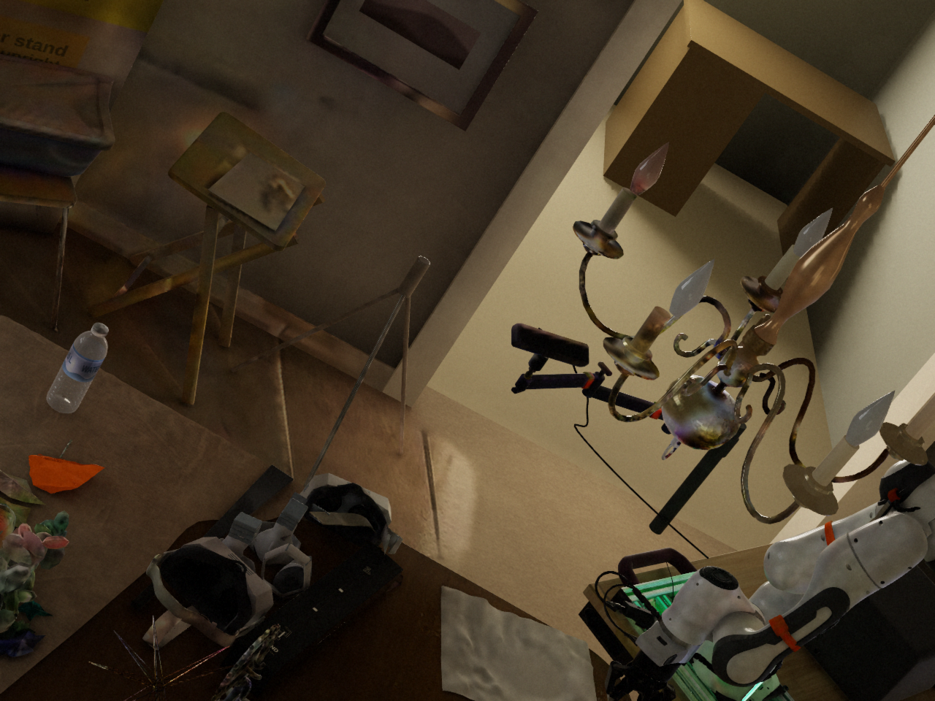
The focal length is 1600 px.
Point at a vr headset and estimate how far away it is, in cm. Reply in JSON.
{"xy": [226, 588], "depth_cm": 274.8}
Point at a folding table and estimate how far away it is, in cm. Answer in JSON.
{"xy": [212, 157], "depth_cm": 425.3}
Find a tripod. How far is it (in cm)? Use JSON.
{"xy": [421, 263], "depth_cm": 429.8}
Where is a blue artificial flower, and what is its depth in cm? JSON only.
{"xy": [20, 645], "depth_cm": 245.7}
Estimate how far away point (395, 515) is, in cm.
460.5
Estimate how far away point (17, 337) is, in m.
3.051
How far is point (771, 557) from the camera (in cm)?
301.7
